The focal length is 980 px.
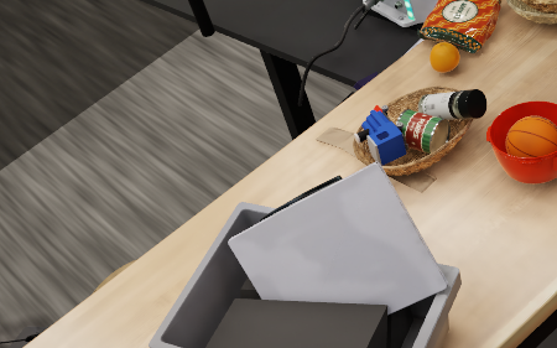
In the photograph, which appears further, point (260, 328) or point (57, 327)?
point (57, 327)

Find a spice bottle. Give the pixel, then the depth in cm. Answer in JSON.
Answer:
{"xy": [438, 107], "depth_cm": 168.3}

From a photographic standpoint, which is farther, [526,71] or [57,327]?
[526,71]

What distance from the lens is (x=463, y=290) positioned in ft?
4.895

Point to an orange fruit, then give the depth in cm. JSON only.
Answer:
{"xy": [448, 60], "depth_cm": 181.8}

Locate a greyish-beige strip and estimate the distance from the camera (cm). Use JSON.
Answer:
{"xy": [343, 141], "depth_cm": 178.8}

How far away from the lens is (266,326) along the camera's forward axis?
4.578 ft

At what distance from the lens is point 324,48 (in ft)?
7.251

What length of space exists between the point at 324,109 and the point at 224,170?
416 millimetres

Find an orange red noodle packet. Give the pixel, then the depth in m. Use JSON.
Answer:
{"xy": [458, 13], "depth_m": 1.908}

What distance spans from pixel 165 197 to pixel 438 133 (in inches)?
70.59

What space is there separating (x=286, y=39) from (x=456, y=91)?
2.116ft

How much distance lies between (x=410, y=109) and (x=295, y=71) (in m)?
1.308

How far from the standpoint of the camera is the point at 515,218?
156.5 cm

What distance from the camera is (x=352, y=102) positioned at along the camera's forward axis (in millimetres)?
1867

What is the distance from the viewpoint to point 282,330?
138.4 centimetres

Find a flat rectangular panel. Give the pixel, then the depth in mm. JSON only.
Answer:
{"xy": [324, 260], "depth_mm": 1385}

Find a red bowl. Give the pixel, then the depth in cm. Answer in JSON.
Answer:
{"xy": [508, 118], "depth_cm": 164.0}

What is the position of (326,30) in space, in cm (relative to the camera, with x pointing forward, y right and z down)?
(225.7, 11.0, -33.1)

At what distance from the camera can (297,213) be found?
4.527 ft

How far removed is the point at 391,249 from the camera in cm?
134.9

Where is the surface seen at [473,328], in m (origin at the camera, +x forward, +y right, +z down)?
(1.439, 0.287, 0.227)

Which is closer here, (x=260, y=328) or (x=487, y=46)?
(x=260, y=328)
